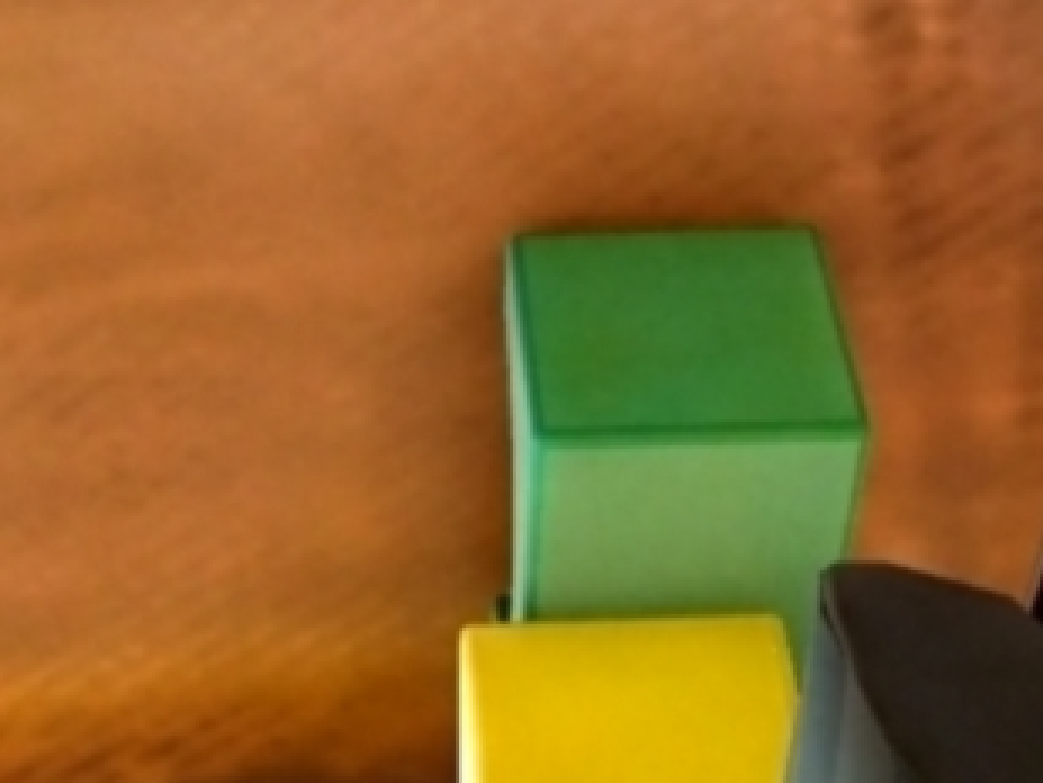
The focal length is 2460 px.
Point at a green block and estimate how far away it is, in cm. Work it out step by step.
Pixel: (680, 501)
Edge pixels: (678, 617), (692, 230)
Size in the image = √((692 − 678)² + (617 − 230)²) = 387 px
Actual size ≈ 3.7 cm
Distance from the camera = focal length × actual size / size in the image = 2460 × 3.7 / 387 = 23.5 cm
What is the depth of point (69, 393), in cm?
25.1
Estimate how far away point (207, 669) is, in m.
0.280
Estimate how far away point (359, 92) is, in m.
0.225
